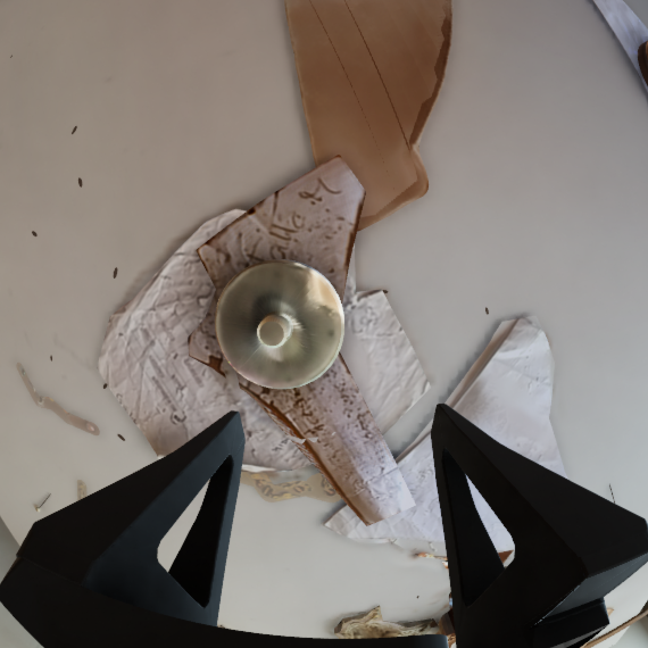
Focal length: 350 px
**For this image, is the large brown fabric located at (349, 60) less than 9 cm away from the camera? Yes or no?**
No.

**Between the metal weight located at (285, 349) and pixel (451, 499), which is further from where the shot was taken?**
Of pixel (451, 499) and the metal weight located at (285, 349), the camera is farther from the metal weight located at (285, 349).

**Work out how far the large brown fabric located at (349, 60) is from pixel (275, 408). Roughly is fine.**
Straight-line distance, the large brown fabric located at (349, 60) to pixel (275, 408): 0.21 m.

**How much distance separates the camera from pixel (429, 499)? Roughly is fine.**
Pixel (429, 499) lies at roughly 0.21 m from the camera.

